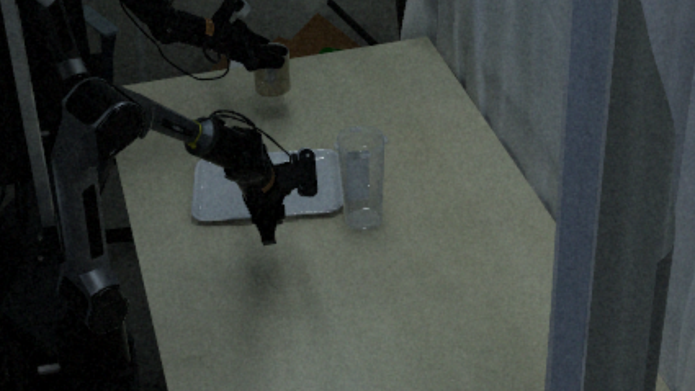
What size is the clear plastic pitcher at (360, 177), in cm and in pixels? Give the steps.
Real size ≈ 18.0 cm
Edges: (360, 125), (360, 230)
Apparent size = 230 - 125 = 105 px
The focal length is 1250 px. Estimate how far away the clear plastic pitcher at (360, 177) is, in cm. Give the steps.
Distance from the camera = focal length × real size / apparent size = 1250 × 18.0 / 105 = 214.3 cm
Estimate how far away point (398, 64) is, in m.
2.63
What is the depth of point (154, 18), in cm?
220.2
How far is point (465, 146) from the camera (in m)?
2.38
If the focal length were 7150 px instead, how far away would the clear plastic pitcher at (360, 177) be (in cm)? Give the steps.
Distance from the camera = focal length × real size / apparent size = 7150 × 18.0 / 105 = 1225.7 cm
